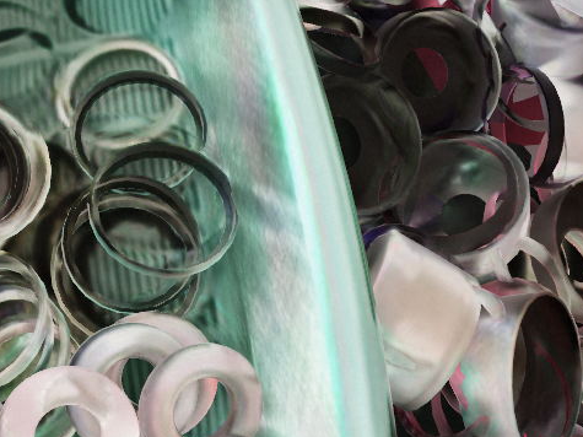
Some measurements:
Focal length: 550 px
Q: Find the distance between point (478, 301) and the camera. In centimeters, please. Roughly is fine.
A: Approximately 22 cm.
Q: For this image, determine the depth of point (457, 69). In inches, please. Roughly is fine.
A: Approximately 12 in.
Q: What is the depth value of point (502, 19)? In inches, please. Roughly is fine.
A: Approximately 10 in.
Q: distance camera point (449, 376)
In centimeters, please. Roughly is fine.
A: Approximately 21 cm.
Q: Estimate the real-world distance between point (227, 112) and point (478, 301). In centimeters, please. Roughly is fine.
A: Approximately 14 cm.
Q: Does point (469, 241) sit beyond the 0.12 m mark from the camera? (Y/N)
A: Y.
